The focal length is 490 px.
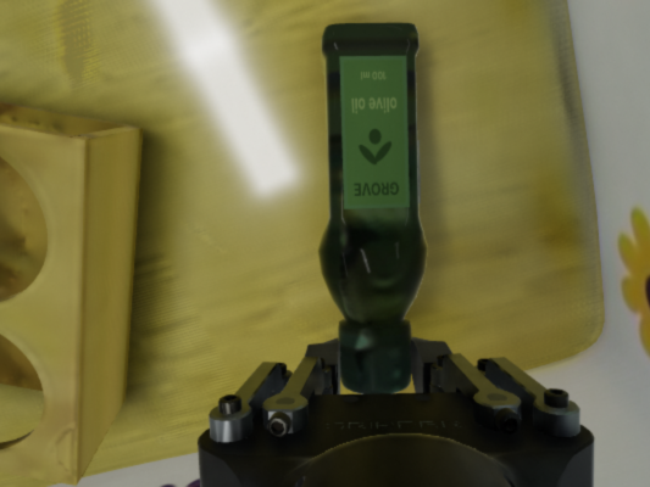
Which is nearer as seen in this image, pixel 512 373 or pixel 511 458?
pixel 511 458

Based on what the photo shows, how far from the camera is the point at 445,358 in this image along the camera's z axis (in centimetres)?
15.3

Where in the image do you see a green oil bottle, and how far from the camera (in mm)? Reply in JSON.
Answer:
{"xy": [371, 258], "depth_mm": 189}

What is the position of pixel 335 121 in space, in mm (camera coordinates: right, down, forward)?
(4, -48, 193)

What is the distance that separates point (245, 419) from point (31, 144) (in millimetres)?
137

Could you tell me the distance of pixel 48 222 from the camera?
19.4cm

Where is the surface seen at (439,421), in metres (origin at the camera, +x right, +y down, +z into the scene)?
(0.029, 0.044, 0.121)

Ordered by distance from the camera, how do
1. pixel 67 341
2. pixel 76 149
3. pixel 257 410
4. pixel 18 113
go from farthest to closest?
pixel 18 113
pixel 67 341
pixel 76 149
pixel 257 410

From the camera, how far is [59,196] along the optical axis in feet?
0.625

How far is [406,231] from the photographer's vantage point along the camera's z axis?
192mm

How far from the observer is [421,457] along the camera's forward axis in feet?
0.267

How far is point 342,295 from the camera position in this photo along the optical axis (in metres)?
0.200

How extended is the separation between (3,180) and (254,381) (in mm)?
192

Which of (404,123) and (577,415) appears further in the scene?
(404,123)

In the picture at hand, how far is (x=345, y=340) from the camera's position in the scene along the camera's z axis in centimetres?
20.5

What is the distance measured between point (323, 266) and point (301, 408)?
9.1 centimetres

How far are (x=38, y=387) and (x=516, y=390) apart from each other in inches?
10.70

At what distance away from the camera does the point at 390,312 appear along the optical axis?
0.653ft
